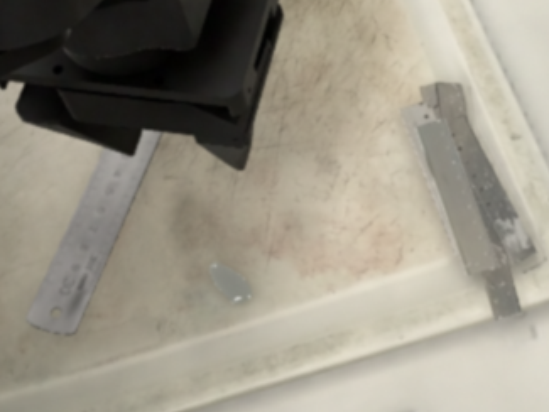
Prompt: How far is the steel ruler at pixel (x=81, y=250) to pixel (x=198, y=127)?
Response: ~127 mm

Prompt: Where along the depth axis is the steel ruler at pixel (x=81, y=250), counting from the camera?
Response: It's 510 mm away.

Prompt: I'd like the distance from the camera to pixel (x=198, y=127).
Response: It's about 410 mm away.

Prompt: Which would the camera see as farther away: pixel (x=441, y=132) or pixel (x=41, y=4)?
Response: Pixel (x=441, y=132), I'd say.

Prompt: What's the depth of pixel (x=152, y=345) in this frame?
Response: Pixel (x=152, y=345) sits about 485 mm away.

Prompt: please estimate depth for pixel (x=399, y=103)
Response: Roughly 523 mm.

Prompt: what is distance of pixel (x=156, y=333) to the camera
Response: About 487 mm.

Prompt: What's the depth to pixel (x=161, y=348)?
Response: Pixel (x=161, y=348) sits about 484 mm away.

